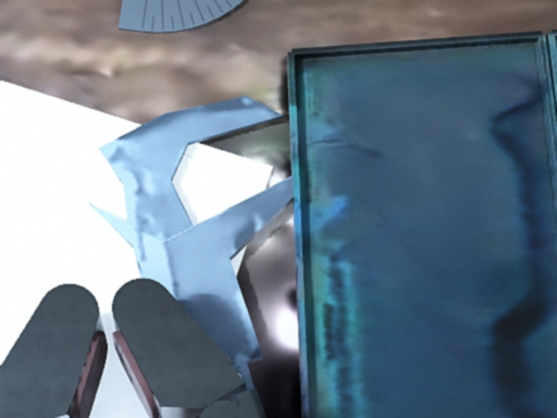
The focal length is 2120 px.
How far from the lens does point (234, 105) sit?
0.78m

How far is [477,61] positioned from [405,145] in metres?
0.04

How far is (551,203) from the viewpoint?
2.559ft

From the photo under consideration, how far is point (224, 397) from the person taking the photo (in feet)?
2.35

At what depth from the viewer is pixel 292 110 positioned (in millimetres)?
780

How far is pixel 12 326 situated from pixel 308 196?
11.7 centimetres

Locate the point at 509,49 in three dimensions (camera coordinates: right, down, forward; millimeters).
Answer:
(87, -60, 794)

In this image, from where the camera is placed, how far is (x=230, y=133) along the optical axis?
0.78m

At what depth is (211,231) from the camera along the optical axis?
76.8 centimetres

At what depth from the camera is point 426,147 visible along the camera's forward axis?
784mm

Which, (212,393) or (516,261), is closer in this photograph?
(212,393)

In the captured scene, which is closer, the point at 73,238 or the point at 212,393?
the point at 212,393

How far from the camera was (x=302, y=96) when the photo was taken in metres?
0.79

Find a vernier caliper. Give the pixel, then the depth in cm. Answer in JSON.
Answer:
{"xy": [209, 300], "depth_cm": 76.2}

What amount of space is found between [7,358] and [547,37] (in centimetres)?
23.5

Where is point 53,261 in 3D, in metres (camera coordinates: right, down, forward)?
(-0.082, 0.019, 0.771)

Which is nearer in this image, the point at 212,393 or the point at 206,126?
the point at 212,393
